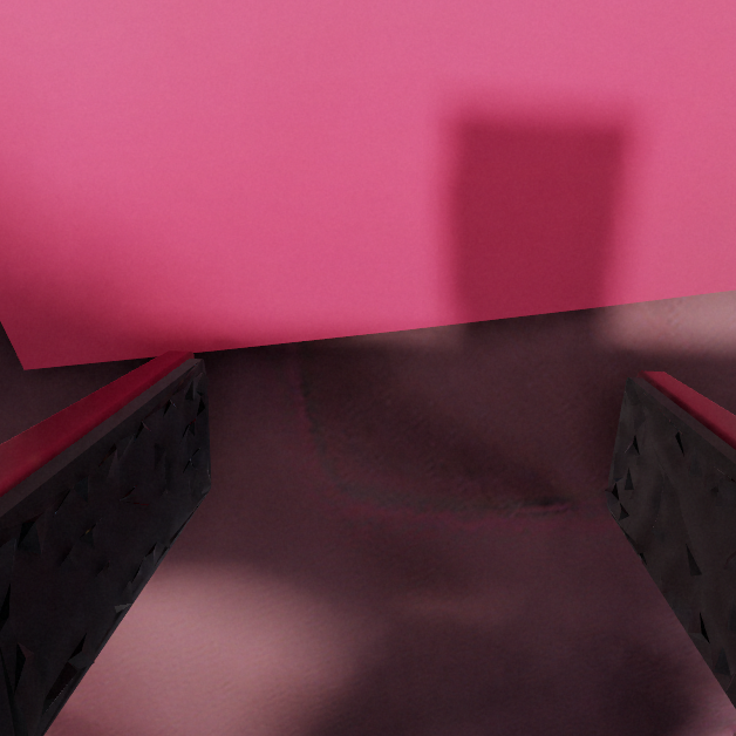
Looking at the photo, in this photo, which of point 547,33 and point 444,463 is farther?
point 444,463

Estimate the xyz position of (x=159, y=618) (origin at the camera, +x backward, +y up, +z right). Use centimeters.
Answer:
(-13.9, -5.8, -4.8)

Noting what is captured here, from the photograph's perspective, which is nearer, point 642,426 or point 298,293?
point 642,426

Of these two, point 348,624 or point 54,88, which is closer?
point 54,88

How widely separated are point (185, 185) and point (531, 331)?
2.61 inches

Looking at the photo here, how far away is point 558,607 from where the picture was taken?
141mm

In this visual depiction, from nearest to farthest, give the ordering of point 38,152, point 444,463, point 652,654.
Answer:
point 38,152, point 444,463, point 652,654

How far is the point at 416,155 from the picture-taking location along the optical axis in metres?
0.09

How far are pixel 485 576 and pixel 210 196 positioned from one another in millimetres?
101

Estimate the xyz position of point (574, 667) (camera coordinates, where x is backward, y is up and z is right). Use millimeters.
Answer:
(-149, -77, 53)

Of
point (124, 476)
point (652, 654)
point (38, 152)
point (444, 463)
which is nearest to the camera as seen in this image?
point (124, 476)

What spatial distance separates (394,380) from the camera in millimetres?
117

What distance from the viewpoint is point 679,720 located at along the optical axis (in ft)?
0.52

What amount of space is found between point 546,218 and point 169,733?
15.5 centimetres

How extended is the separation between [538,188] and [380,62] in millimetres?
31

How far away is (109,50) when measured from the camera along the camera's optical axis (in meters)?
0.08

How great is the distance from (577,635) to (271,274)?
11.6 cm

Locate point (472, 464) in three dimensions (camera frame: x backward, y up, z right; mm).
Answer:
(-125, -20, 22)

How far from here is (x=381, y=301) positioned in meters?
0.11

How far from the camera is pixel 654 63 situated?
85 mm

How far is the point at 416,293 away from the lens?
105 millimetres

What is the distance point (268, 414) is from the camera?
0.12 metres

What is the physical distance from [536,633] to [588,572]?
2.2 cm
